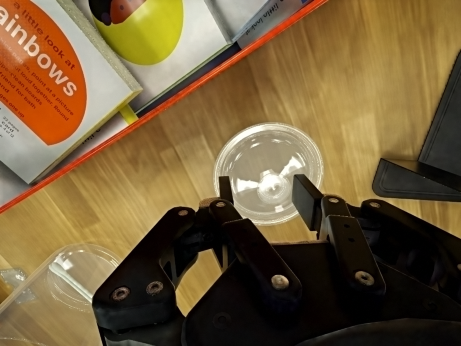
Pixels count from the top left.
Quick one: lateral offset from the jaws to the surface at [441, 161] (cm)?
17cm to the right
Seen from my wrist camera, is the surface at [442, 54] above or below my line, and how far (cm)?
9cm up
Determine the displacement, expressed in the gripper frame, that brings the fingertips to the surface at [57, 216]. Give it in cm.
18cm to the left, then 5cm down, then 5cm forward
